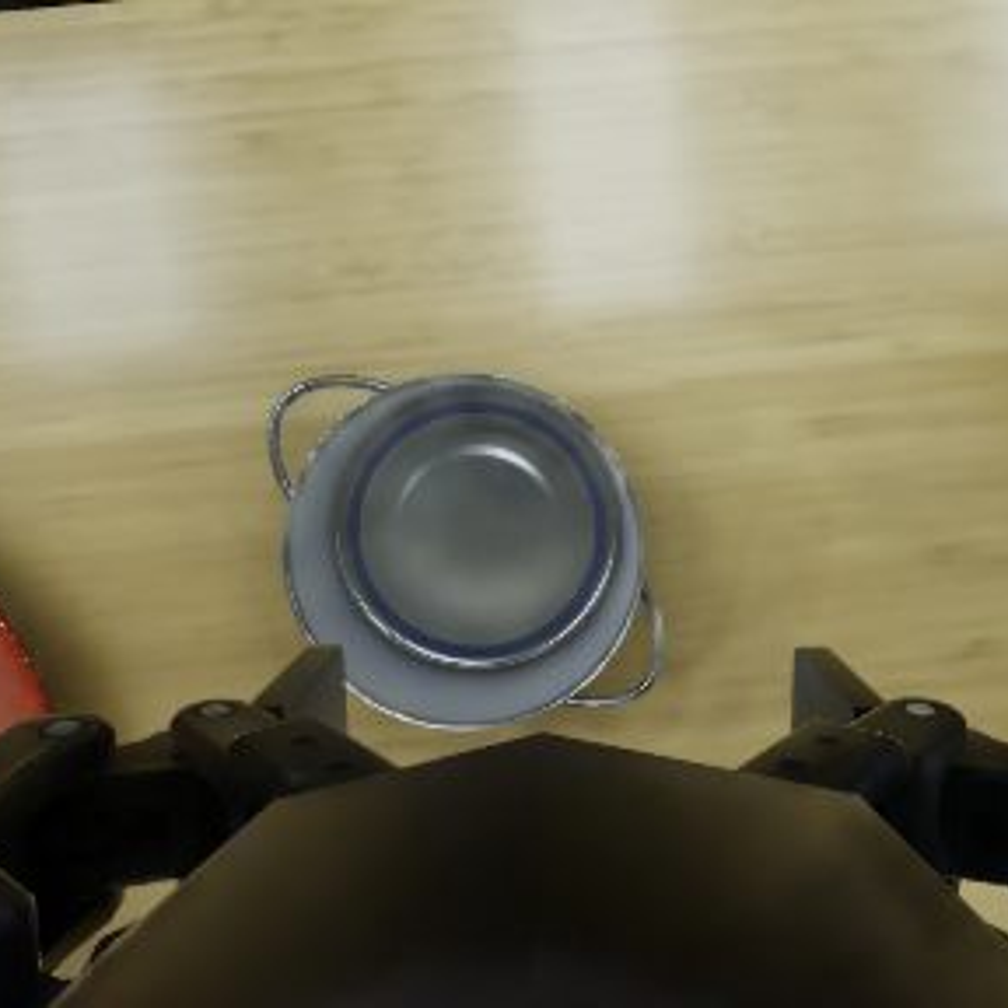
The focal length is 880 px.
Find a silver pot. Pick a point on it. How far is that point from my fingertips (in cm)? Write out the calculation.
Where the fingertips would meet: at (568, 675), depth ≈ 18.3 cm
Silver pot: at (470, 600), depth ≈ 34.0 cm
Ahead = object depth − fingertip depth = 34.0 − 18.3 = 15.7 cm
Right of the fingertips ≈ -3.8 cm
Down from the fingertips ≈ 0.2 cm
Straight-line distance = √(ahead² + right² + down²) = √(15.7² + (-3.8)² + 0.2²) = 16.2 cm
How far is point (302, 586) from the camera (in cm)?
29.2
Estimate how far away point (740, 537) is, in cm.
34.3
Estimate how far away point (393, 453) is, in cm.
33.3
